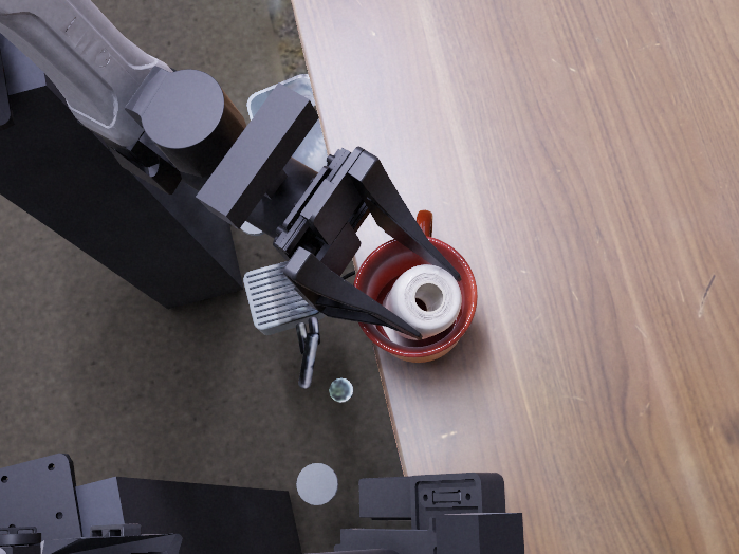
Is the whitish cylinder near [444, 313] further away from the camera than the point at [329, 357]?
no

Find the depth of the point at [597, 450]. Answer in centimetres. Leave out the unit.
77

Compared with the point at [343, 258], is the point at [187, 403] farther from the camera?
yes

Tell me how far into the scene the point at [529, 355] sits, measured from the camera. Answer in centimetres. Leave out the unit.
79

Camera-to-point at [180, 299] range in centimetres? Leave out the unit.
169

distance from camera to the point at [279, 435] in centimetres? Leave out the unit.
166

